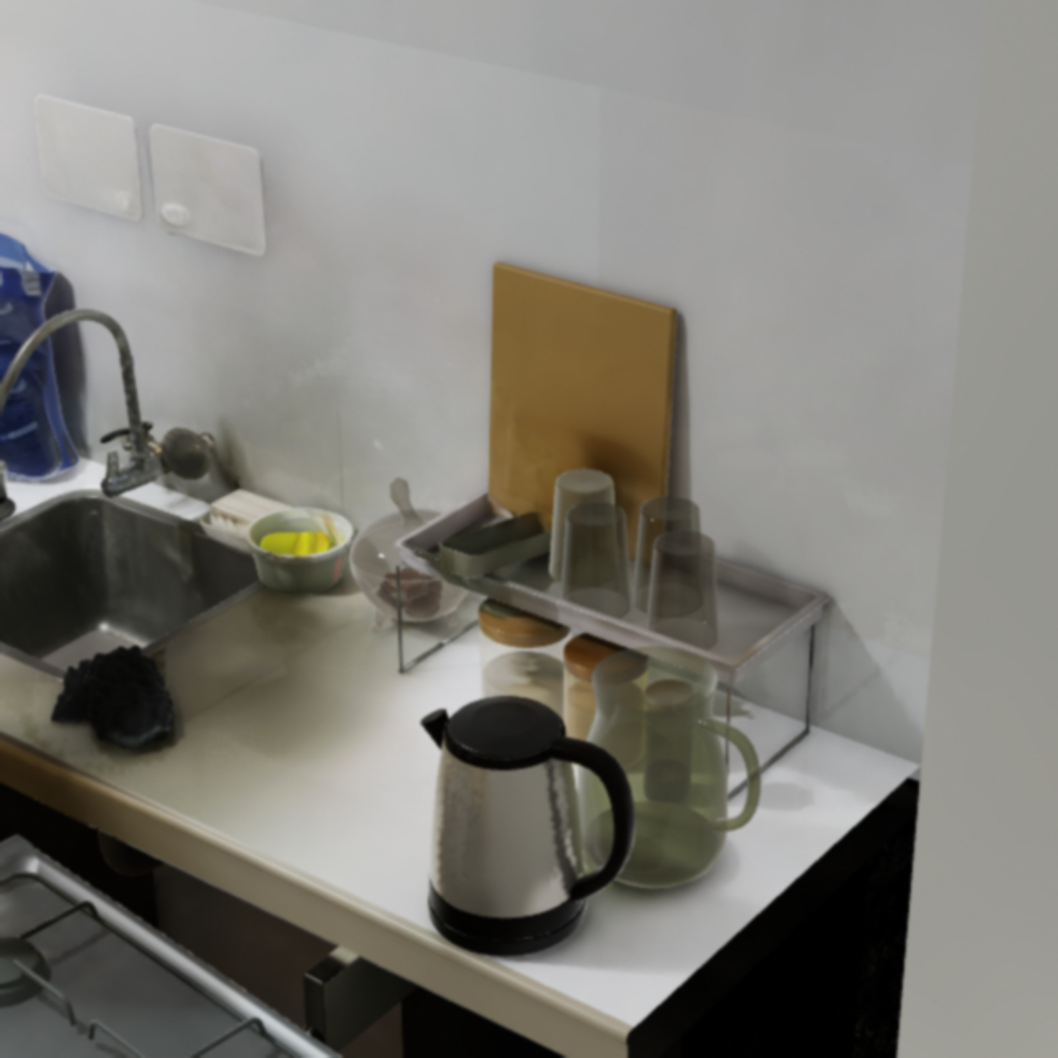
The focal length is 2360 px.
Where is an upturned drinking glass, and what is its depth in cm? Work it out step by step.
Location: (686, 566)
Edge pixels: (650, 590), (715, 590)
Span in the image = 715 - 650 = 65 px
Actual span ≈ 6.7 cm
Depth = focal length · actual span / span in the image = 2360 · 6.7 / 65 = 243.3 cm
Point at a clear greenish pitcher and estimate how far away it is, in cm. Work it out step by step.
Location: (655, 729)
Edge pixels: (650, 646), (699, 877)
Span in the image = √((699 - 650)² + (877 - 646)²) = 236 px
Actual span ≈ 22.8 cm
Depth = focal length · actual span / span in the image = 2360 · 22.8 / 236 = 228.0 cm
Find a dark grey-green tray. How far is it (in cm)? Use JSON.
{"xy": [508, 536], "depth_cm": 260.6}
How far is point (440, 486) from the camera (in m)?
2.768
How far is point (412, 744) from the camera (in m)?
2.528
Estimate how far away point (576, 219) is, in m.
2.492
